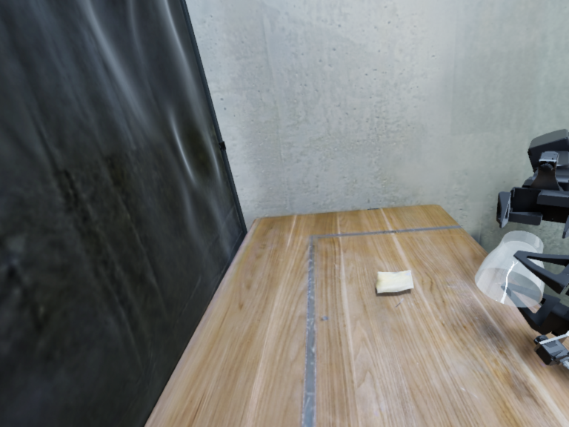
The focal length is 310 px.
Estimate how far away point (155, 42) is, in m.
0.725
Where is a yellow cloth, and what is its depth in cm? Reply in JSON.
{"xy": [404, 280], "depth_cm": 74.2}
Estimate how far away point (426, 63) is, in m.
1.052
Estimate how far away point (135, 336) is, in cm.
47.8
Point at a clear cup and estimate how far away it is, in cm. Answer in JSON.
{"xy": [508, 279], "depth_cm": 54.2}
